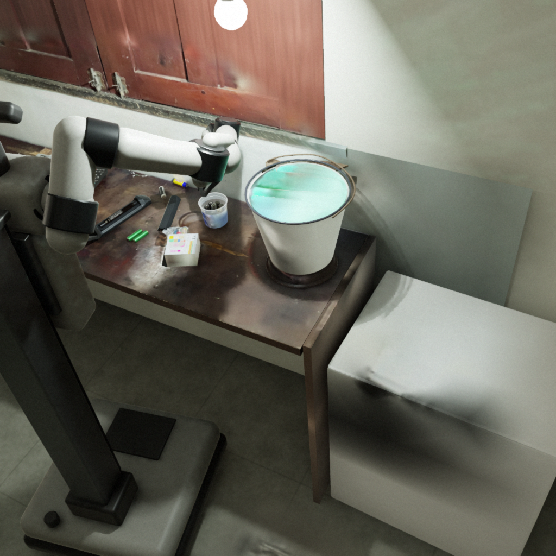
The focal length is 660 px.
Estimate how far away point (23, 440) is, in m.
2.307
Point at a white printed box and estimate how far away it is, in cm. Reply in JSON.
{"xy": [189, 249], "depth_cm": 174.0}
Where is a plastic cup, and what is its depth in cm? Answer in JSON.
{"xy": [210, 219], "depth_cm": 183.8}
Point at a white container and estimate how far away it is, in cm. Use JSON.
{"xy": [307, 266], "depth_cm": 162.3}
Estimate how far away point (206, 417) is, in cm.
232.1
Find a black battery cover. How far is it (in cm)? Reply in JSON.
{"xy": [173, 200], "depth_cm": 194.7}
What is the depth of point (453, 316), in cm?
169.9
